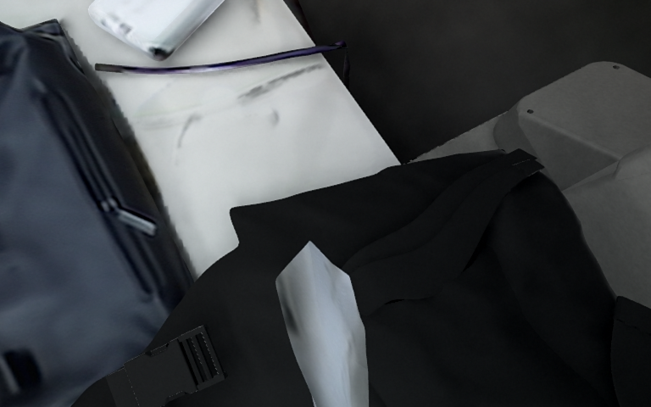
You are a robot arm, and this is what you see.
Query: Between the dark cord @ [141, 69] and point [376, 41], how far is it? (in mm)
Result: About 935 millimeters apart.
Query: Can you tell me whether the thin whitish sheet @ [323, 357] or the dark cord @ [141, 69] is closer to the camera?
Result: Closer: the thin whitish sheet
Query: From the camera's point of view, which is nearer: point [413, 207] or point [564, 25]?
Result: It's point [413, 207].
